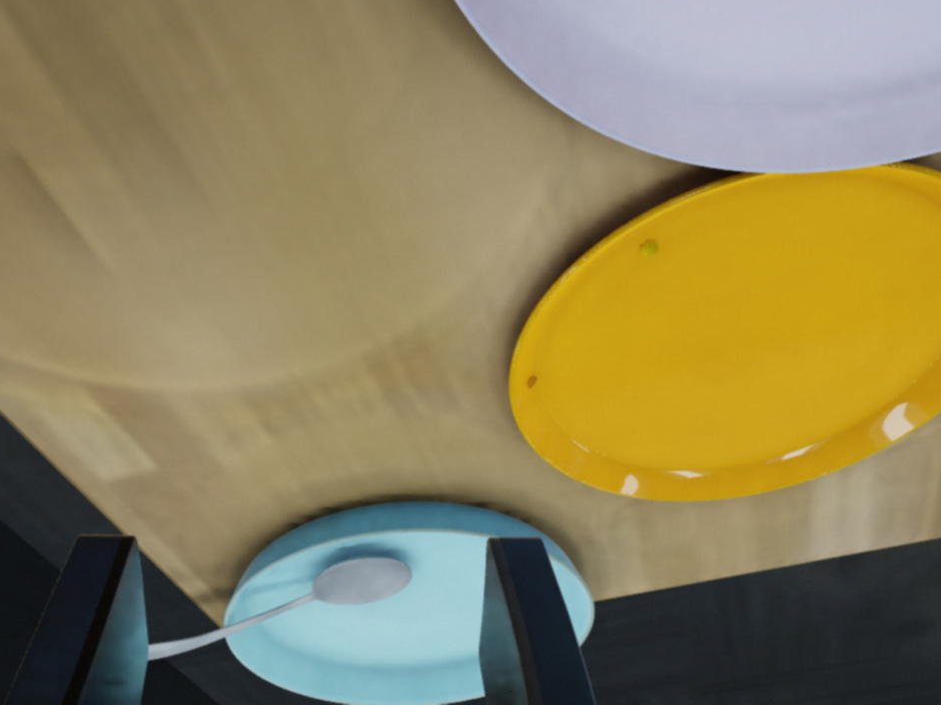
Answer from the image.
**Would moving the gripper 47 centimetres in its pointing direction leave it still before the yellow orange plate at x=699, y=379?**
no

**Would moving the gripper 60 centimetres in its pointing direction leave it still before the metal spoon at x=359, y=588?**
no

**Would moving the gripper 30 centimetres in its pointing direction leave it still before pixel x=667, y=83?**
no

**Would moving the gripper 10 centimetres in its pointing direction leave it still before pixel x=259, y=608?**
yes

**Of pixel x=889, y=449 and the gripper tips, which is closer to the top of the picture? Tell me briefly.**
Pixel x=889, y=449 is closer to the top edge than the gripper tips.

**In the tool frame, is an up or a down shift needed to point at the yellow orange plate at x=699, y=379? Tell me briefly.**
It's down.

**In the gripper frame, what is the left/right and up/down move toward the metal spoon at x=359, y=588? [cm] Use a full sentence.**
The lateral and vertical move bringing the gripper in line with the metal spoon at x=359, y=588 is 0.9 centimetres right and 23.1 centimetres down.

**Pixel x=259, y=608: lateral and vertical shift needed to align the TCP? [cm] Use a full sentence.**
The horizontal and vertical correction to target pixel x=259, y=608 is 4.4 centimetres left and 25.7 centimetres down.

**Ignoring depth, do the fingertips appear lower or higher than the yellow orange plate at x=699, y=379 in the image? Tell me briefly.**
The fingertips are lower in the image.

